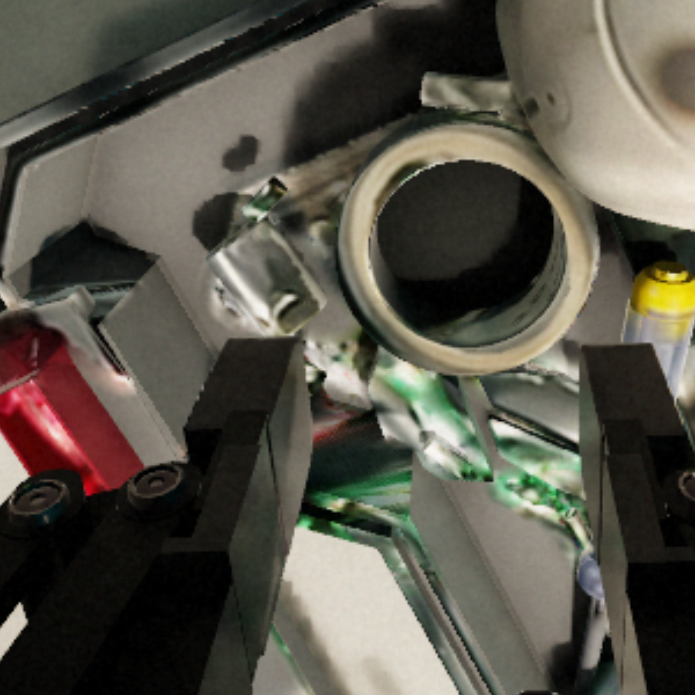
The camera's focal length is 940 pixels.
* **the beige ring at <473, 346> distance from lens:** 18.1cm
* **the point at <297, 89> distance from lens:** 19.4cm
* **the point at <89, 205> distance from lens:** 20.9cm
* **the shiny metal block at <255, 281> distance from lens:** 19.6cm
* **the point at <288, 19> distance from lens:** 15.7cm
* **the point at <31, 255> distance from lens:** 18.7cm
